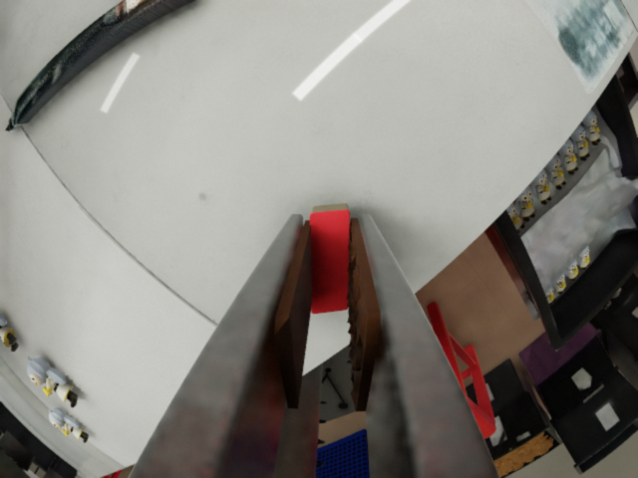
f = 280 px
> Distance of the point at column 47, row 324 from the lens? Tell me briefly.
Estimated at 13.5cm.
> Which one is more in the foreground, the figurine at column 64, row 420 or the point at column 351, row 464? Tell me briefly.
Going with the figurine at column 64, row 420.
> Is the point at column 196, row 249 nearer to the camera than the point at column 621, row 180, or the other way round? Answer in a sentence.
The point at column 196, row 249 is nearer the lens.
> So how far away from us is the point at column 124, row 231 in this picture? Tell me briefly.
Somewhere near 10.3cm.
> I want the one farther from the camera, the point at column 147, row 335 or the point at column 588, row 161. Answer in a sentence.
The point at column 588, row 161 is deeper.
